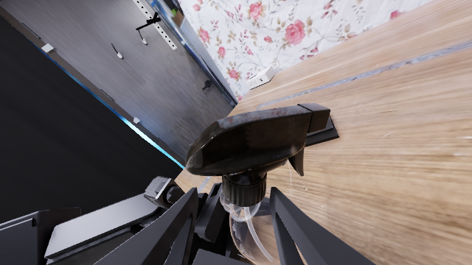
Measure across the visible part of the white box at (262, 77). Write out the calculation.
Actual size ≈ 15.1 cm
Opposite edges: (247, 85), (274, 71)
Size in the image = sqrt((274 - 247)^2 + (85 - 71)^2) = 30 px
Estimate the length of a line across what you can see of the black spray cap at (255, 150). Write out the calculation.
Actual size ≈ 7.9 cm
Opposite edges: (213, 176), (327, 107)
Size in the image = sqrt((327 - 213)^2 + (176 - 107)^2) = 133 px
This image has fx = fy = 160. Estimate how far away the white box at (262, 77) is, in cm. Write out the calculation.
Depth = focal length * actual size / size in the image = 160 * 15.1 / 30 = 80.5 cm
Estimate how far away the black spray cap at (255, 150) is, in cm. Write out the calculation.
Depth = focal length * actual size / size in the image = 160 * 7.9 / 133 = 9.5 cm
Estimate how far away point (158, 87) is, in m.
1.697
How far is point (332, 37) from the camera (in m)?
0.548
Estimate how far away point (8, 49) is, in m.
1.082
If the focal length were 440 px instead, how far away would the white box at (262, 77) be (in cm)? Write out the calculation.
Depth = focal length * actual size / size in the image = 440 * 15.1 / 30 = 221.5 cm
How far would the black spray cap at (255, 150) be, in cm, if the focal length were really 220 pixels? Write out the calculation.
Depth = focal length * actual size / size in the image = 220 * 7.9 / 133 = 13.1 cm
